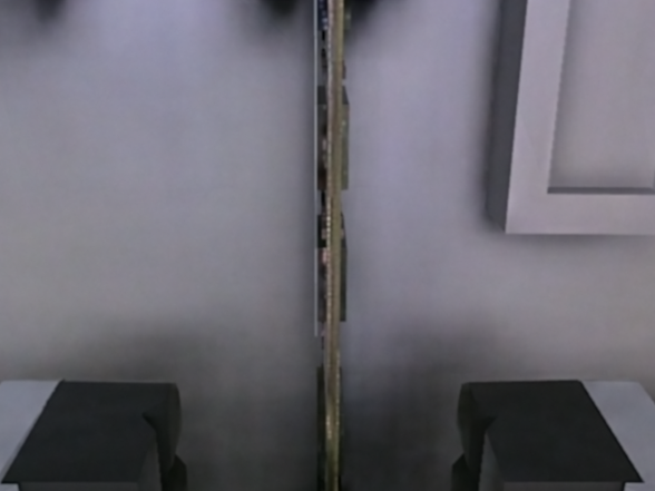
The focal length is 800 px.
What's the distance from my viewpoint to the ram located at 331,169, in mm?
70
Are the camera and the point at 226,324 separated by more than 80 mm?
Yes.
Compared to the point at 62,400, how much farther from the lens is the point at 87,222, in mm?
40
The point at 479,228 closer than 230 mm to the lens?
Yes.
